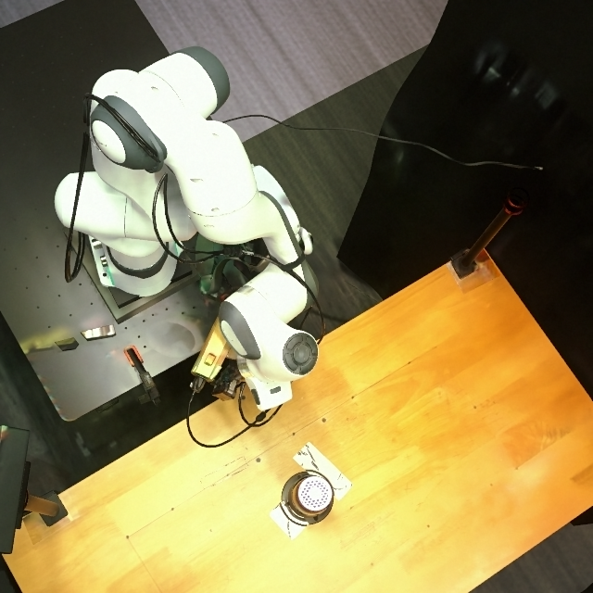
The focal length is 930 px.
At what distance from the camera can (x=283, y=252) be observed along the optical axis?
4.941 feet

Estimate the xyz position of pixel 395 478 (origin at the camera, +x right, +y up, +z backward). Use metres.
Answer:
(0.203, -0.375, -1.914)

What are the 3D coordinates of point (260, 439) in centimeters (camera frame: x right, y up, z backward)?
(-7.3, -29.5, -191.2)

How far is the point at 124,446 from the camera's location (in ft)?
8.972

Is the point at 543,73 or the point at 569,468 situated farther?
the point at 569,468

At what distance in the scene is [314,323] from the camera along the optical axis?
2.893 metres

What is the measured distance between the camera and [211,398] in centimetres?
279.8

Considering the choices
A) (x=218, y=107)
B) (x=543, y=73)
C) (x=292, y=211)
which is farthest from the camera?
(x=292, y=211)

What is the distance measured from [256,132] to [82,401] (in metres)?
1.404

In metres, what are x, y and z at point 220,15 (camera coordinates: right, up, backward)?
(-0.258, 0.962, -3.175)

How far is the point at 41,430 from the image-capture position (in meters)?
2.726

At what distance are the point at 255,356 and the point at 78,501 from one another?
0.574m

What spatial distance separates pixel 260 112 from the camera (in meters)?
3.084

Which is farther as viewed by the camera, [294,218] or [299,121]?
[299,121]

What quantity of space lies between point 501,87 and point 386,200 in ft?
2.385

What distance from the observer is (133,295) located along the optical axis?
1.922m

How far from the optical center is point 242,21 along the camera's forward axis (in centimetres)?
317.5

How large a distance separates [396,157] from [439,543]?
2.897 ft

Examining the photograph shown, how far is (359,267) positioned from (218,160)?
161.0cm

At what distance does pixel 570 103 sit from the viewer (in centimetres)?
154.7

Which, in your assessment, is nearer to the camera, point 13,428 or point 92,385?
point 13,428

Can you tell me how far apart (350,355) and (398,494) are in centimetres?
30.5

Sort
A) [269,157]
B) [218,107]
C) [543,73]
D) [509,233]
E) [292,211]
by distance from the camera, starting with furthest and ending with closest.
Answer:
[269,157], [509,233], [292,211], [543,73], [218,107]
